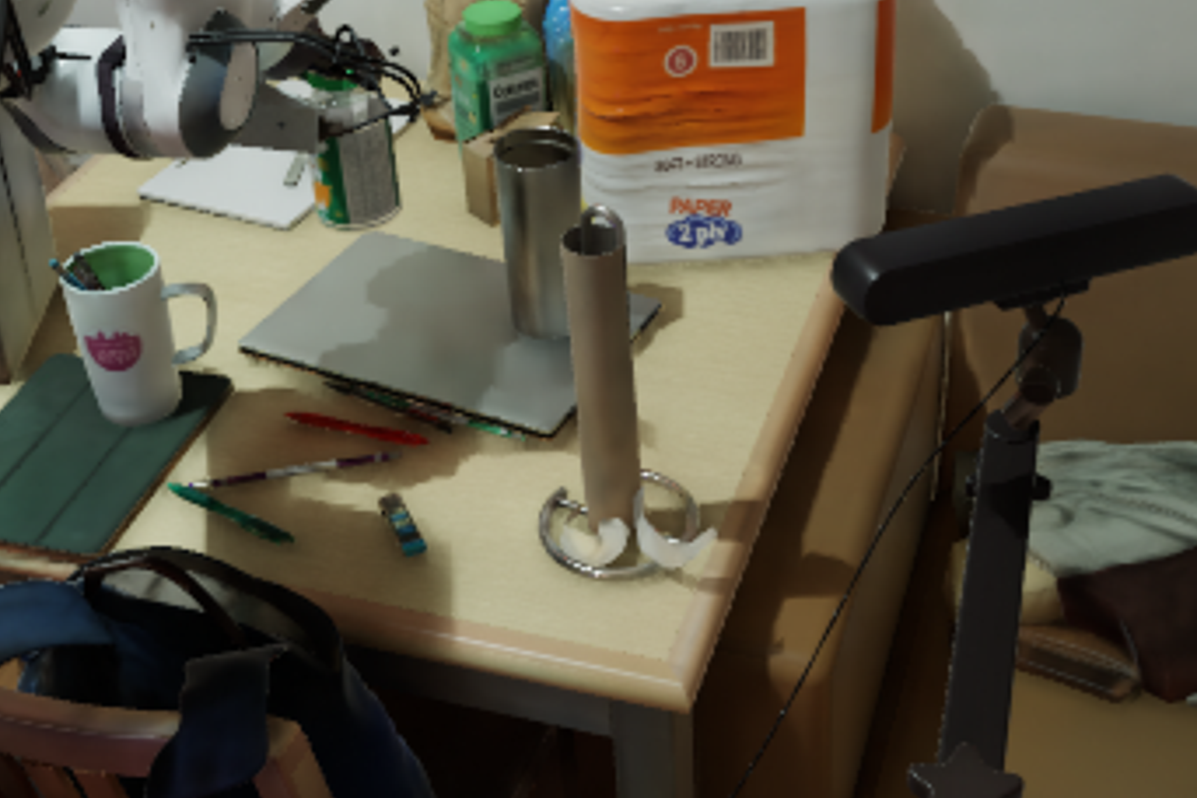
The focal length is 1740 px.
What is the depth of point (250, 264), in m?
1.833
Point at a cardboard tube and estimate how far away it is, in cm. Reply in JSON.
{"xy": [596, 428], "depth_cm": 137.5}
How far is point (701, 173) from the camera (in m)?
1.749
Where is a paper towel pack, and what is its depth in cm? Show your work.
Position in the image: (701, 43)
Opposite edges: (577, 93), (892, 73)
Size in the image = √((892 - 577)² + (93 - 73)²) = 316 px
Physical size ≈ 31.1 cm
Depth = focal length × physical size / size in the image = 1740 × 31.1 / 316 = 171.2 cm
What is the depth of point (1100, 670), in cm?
169.0
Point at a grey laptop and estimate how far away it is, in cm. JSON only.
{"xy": [386, 334], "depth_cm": 167.6}
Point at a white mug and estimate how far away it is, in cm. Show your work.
Position in the image: (138, 376)
Opposite edges: (120, 242), (175, 405)
Size in the image = √((175 - 120)² + (405 - 242)²) = 172 px
Physical size ≈ 15.7 cm
Depth = focal length × physical size / size in the image = 1740 × 15.7 / 172 = 158.8 cm
